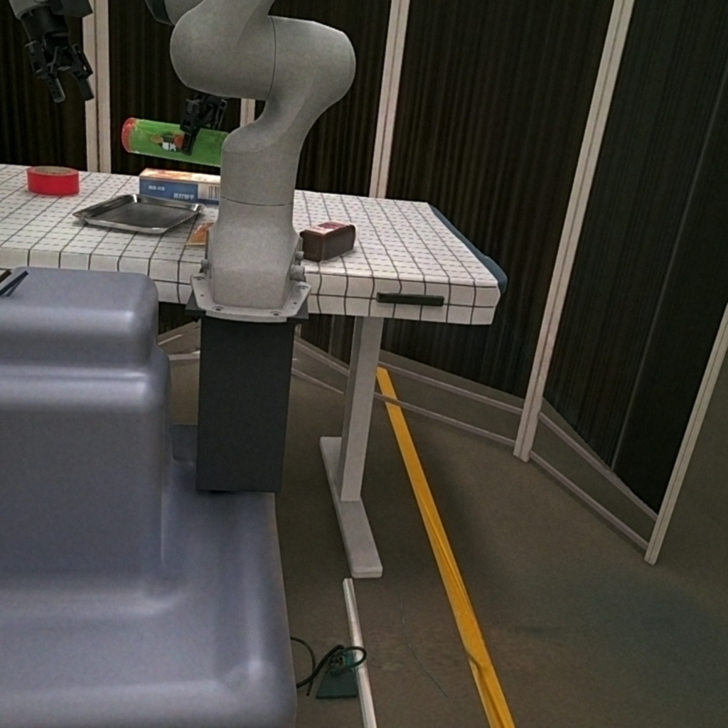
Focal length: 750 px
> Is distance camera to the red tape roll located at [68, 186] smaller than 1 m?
no
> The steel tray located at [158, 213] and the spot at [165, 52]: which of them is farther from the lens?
the spot at [165, 52]
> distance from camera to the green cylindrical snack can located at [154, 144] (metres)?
1.44 m
